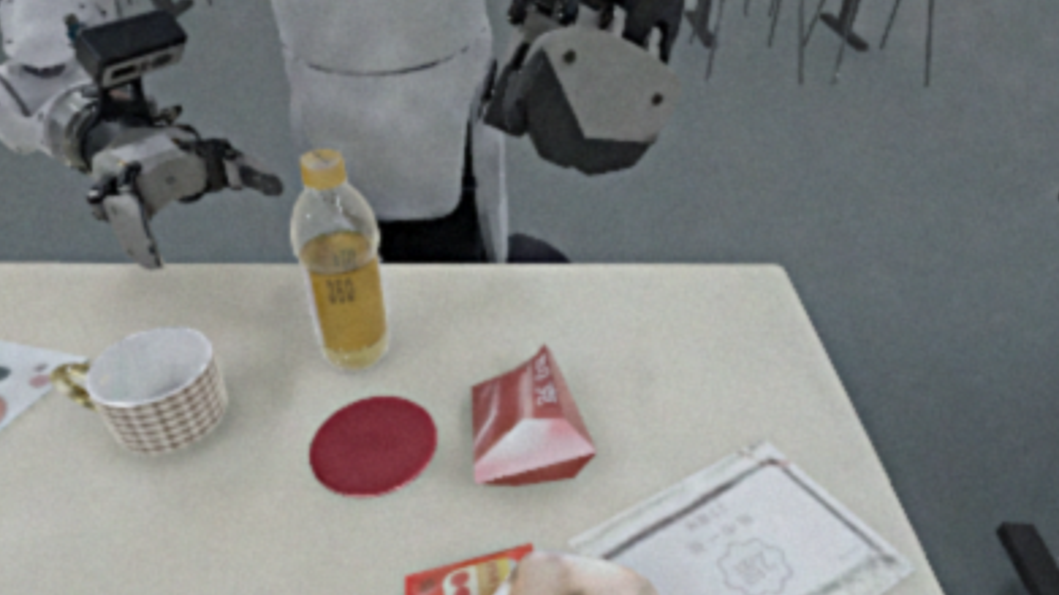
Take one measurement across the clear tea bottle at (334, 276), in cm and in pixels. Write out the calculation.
Real size ≈ 5.5 cm
Edges: (304, 281), (379, 271)
Size in the image = √((379 - 304)² + (281 - 271)²) = 76 px
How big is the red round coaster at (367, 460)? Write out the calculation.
Real size ≈ 9.3 cm
Edges: (309, 448), (437, 448)
Size in the image = 437 - 309 = 128 px
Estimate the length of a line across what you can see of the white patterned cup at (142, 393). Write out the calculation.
Real size ≈ 9.2 cm
Edges: (120, 340), (168, 453)
Size in the image = √((168 - 120)² + (453 - 340)²) = 123 px
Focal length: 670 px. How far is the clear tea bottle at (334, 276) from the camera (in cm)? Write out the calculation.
Depth = focal length × real size / size in the image = 670 × 5.5 / 76 = 48.5 cm
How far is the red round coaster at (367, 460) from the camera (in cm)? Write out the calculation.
Depth = focal length × real size / size in the image = 670 × 9.3 / 128 = 48.7 cm
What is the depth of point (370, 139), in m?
0.701
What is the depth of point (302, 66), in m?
0.684
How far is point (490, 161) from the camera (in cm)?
80.0
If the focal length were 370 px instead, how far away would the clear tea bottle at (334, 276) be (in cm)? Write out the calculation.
Depth = focal length × real size / size in the image = 370 × 5.5 / 76 = 26.8 cm
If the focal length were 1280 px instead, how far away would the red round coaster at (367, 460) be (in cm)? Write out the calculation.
Depth = focal length × real size / size in the image = 1280 × 9.3 / 128 = 93.0 cm
